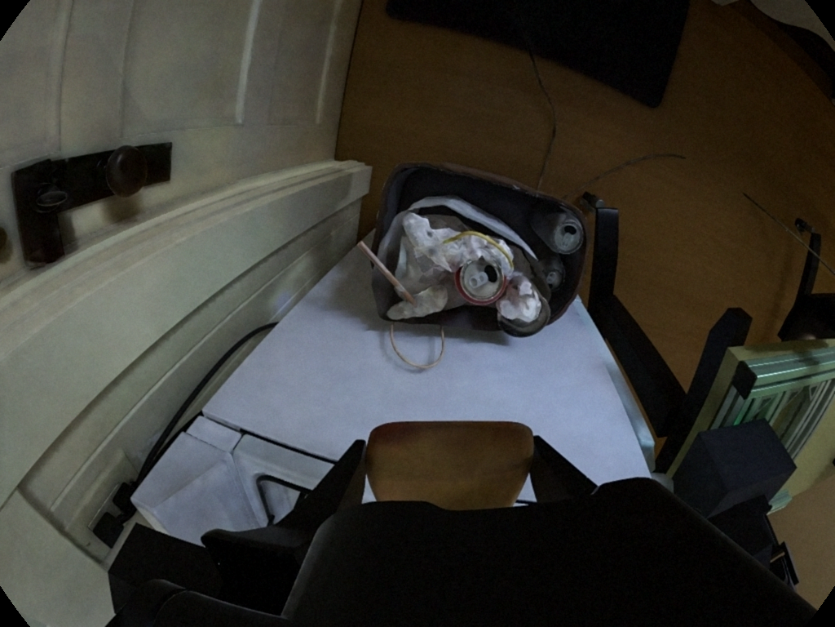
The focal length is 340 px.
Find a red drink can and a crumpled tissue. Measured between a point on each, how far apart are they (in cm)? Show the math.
Red drink can: at (477, 282), depth: about 39.9 cm
Crumpled tissue: at (405, 310), depth: about 45.3 cm
Offset in the image plane: about 9.2 cm
Depth offset = 45.3 - 39.9 = 5.4 cm
Distance = sqrt(offset in the image plane^2 + depth offset^2) = sqrt(9.2^2 + 5.4^2) = 10.7 cm
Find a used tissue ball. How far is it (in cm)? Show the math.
Location: (524, 295)
Opposite edges: (511, 319), (532, 284)
Span in pixels = sqrt((532 - 511)^2 + (319 - 284)^2) = 41 px
Physical span: about 5.5 cm
Distance = focal length * physical span / span in pixels = 340 * 5.5 / 41 = 45.6 cm
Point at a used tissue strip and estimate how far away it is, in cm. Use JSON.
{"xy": [421, 240], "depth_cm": 36.2}
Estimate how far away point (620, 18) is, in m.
0.65
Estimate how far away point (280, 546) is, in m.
0.07
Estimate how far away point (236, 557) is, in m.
0.07
